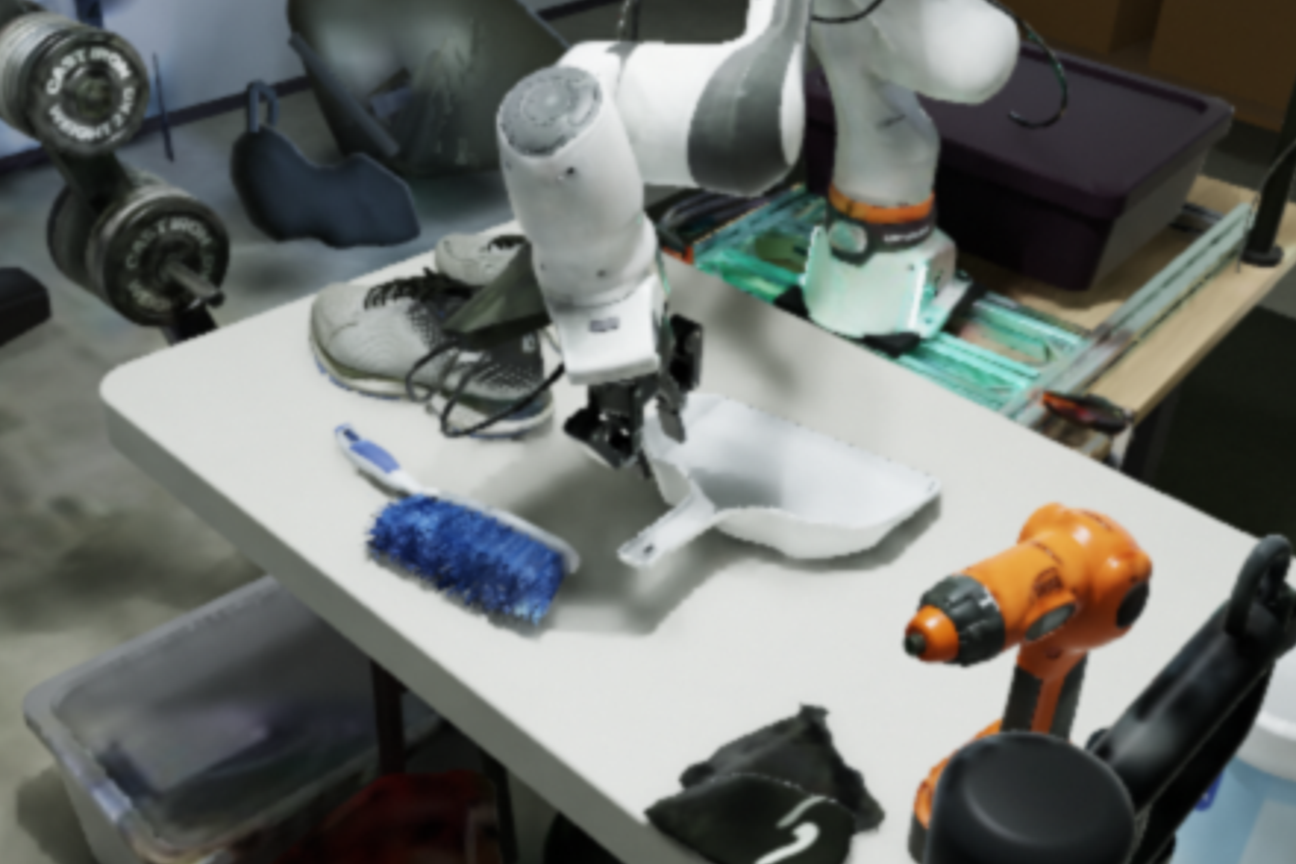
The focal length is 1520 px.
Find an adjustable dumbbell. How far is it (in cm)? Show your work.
Location: (80, 113)
Edges: (7, 123), (51, 11)
Size in pixels = sqrt((51 - 7)^2 + (123 - 11)^2) = 120 px
Actual size: about 12.3 cm
Depth = focal length * actual size / size in pixels = 1520 * 12.3 / 120 = 155.8 cm
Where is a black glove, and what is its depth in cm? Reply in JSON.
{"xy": [809, 839], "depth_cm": 96.1}
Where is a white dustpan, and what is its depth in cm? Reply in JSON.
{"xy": [797, 471], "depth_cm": 133.2}
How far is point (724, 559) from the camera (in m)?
1.23
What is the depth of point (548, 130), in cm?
95.1
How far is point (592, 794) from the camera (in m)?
1.03
